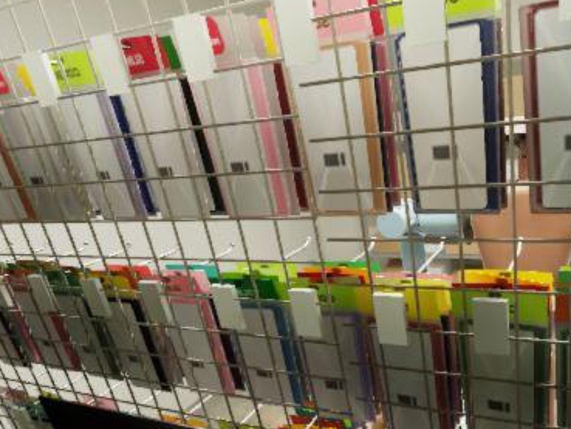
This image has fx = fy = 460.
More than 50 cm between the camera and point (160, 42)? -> Yes.
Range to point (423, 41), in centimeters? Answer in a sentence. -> From the viewpoint of this photo, point (423, 41) is 39.0 cm away.
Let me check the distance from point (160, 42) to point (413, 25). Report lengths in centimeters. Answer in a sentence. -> A straight line from point (160, 42) to point (413, 25) would be 30.8 cm long.
